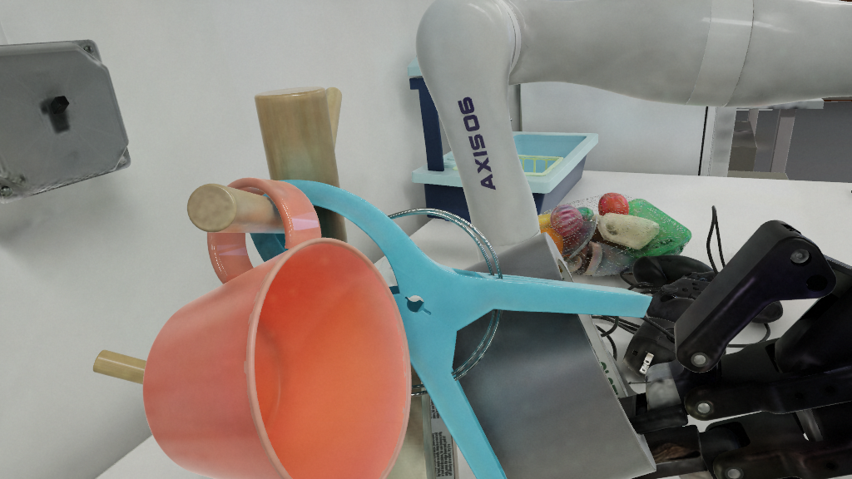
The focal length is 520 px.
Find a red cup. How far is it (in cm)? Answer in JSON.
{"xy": [214, 379], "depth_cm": 9.7}
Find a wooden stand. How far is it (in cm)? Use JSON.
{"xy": [301, 137], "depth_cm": 16.2}
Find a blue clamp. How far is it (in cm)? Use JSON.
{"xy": [448, 293], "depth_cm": 14.8}
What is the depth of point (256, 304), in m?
0.096
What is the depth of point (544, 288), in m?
0.149
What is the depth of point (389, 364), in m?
0.142
